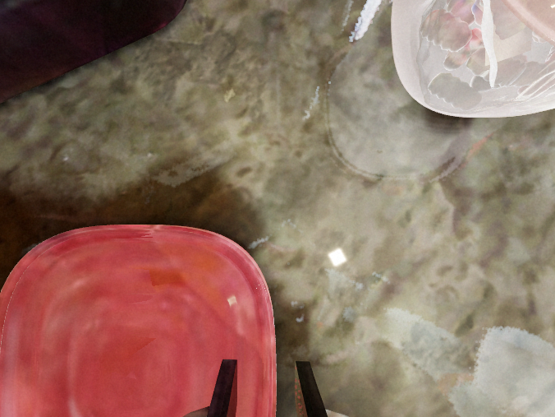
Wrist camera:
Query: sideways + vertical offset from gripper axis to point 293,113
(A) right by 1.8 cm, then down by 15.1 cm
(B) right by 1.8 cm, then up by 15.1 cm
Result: B
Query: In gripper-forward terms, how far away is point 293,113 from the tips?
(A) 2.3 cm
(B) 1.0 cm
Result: A
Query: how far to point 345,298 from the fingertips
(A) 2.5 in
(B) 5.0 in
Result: A
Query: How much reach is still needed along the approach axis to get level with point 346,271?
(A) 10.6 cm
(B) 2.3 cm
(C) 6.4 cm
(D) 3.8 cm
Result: B
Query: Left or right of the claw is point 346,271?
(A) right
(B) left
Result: A
